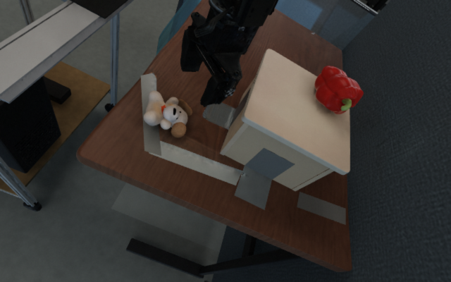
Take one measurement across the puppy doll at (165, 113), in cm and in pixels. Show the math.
Physical span ~ 5.7 cm
Edges: (146, 107), (187, 121)
Span in the image = sqrt((187 - 146)**2 + (121 - 107)**2) = 43 px
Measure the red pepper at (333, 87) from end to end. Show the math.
Physical span ~ 6.3 cm
Edges: (318, 76), (355, 105)
Span in the image = sqrt((355 - 318)**2 + (105 - 76)**2) = 47 px
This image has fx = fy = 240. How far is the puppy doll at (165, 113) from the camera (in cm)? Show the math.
Depth = focal length * physical span / span in the image = 240 * 5.7 / 43 = 31.8 cm
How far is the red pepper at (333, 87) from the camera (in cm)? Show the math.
Depth = focal length * physical span / span in the image = 240 * 6.3 / 47 = 32.2 cm
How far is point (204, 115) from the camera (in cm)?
37.7
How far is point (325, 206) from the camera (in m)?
0.382
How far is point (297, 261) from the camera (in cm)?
42.9
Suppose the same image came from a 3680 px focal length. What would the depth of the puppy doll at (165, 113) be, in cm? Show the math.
Depth = focal length * physical span / span in the image = 3680 * 5.7 / 43 = 487.8 cm
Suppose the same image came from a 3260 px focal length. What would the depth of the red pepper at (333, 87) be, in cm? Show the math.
Depth = focal length * physical span / span in the image = 3260 * 6.3 / 47 = 437.0 cm
